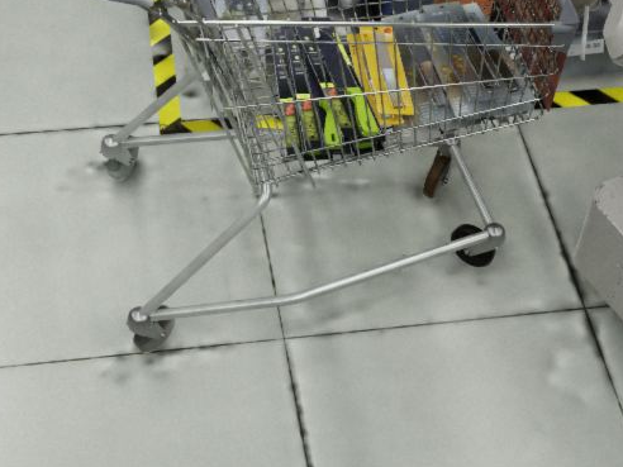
Estimate, in the real 3D scene, the distance from the point at column 519, row 147 to the point at column 204, row 123. In feet, please. A rough figure will do.
Answer: 2 ft.
Estimate, in the real 3D scene, the distance from the point at column 619, row 439 to the point at column 70, row 277. In feet, please. A rough figure will do.
Answer: 4 ft.
Estimate, in the real 3D scene, the distance from the point at column 467, row 327 to the point at column 34, row 290. In feet, please. A rough figure will do.
Answer: 3 ft.
How far away from the viewer does the point at column 4, row 151 sit (feet)? A rough figure will do.
Answer: 10 ft.
Is the point at column 519, row 147 less than 21 ft away from where the picture was taken? Write 1 for yes and 0 for no.
Answer: 1
Camera distance of the point at column 204, row 123 (feet)? A rough figure will do.
Answer: 10 ft.
What distance is the point at column 70, row 277 from the camera at (feet)? A rough figure will do.
Answer: 9 ft.
What's the range from the camera to the point at column 619, row 439 (feet)? A rough figure will do.
Answer: 8 ft.
